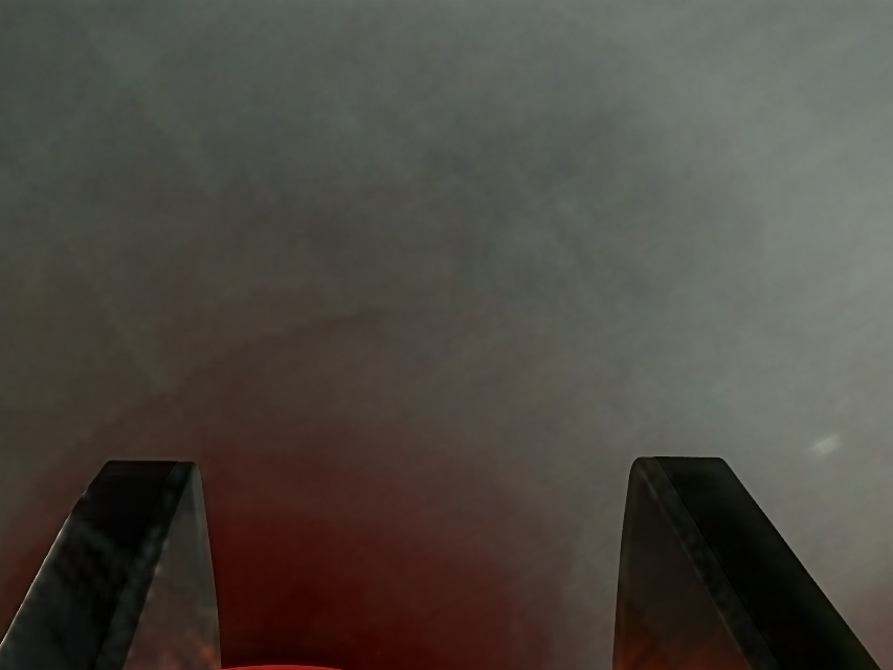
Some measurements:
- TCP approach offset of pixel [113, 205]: 8 centimeters
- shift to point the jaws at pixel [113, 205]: left by 4 centimeters; up by 1 centimeter
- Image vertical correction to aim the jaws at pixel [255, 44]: up
